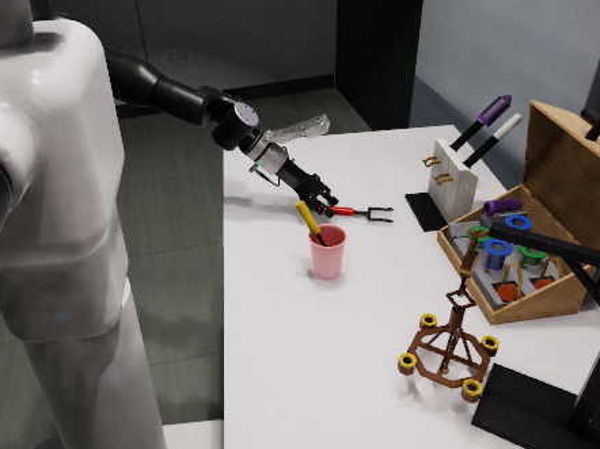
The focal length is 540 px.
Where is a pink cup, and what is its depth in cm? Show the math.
Location: (333, 257)
Edges: (327, 224), (327, 280)
Apparent span = 280 - 224 = 56 px
True span ≈ 10.2 cm
Depth = focal length · true span / apparent span = 540 · 10.2 / 56 = 98.4 cm
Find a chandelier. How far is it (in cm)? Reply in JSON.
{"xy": [471, 389], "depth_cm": 72.0}
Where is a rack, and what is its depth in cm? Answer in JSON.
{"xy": [451, 202], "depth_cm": 104.4}
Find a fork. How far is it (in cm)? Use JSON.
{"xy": [338, 212], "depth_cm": 112.5}
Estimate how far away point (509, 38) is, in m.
1.302
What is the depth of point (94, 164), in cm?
58.7
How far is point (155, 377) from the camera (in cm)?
175.0
